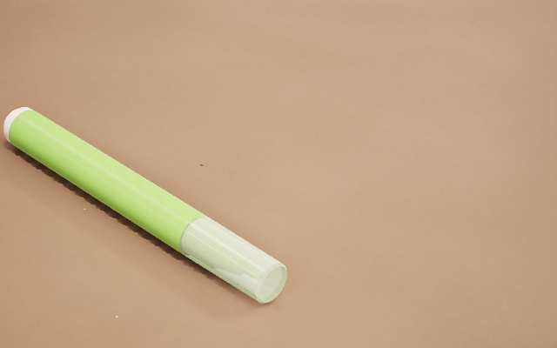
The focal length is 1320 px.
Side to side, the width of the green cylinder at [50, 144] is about 0.6 inches.
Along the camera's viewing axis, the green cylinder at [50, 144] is 18.3 inches out.
